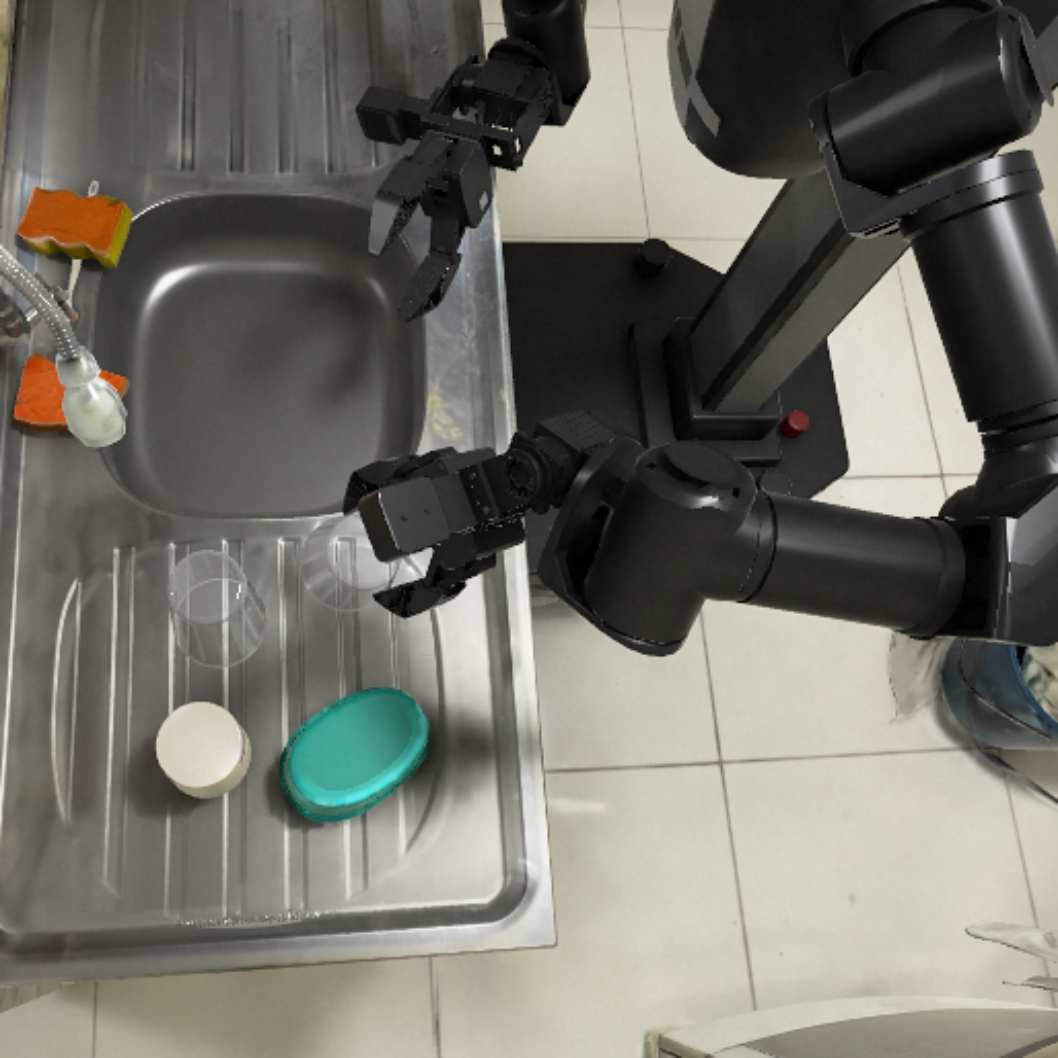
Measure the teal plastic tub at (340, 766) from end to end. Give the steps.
Physical size ≈ 14.7 cm
Edge pixels: (288, 798), (421, 709)
Apparent size = √((421 - 288)² + (798 - 709)²) = 160 px
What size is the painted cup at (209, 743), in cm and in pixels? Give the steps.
Physical size ≈ 7.1 cm
Edge pixels: (169, 777), (236, 722)
Apparent size = √((236 - 169)² + (777 - 722)²) = 87 px
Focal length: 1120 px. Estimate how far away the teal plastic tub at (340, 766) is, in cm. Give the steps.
Distance from the camera = focal length × physical size / apparent size = 1120 × 14.7 / 160 = 102.9 cm
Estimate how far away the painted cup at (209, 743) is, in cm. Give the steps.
Distance from the camera = focal length × physical size / apparent size = 1120 × 7.1 / 87 = 91.4 cm
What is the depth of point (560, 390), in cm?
179.5
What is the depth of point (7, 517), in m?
1.074
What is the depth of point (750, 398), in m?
1.642
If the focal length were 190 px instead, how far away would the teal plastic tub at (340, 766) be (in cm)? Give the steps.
Distance from the camera = focal length × physical size / apparent size = 190 × 14.7 / 160 = 17.5 cm
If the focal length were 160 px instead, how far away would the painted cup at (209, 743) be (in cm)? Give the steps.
Distance from the camera = focal length × physical size / apparent size = 160 × 7.1 / 87 = 13.1 cm
